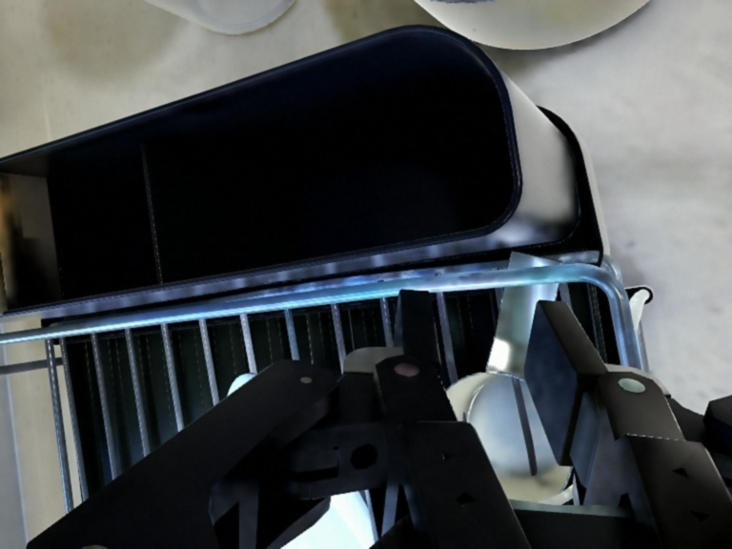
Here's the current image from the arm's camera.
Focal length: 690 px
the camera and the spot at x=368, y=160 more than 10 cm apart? yes
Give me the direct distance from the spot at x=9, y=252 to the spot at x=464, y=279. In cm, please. 18.0 cm
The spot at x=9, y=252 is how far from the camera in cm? 26.9 cm
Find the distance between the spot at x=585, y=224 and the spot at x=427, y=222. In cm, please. 6.7 cm
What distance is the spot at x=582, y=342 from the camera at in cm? 14.7 cm
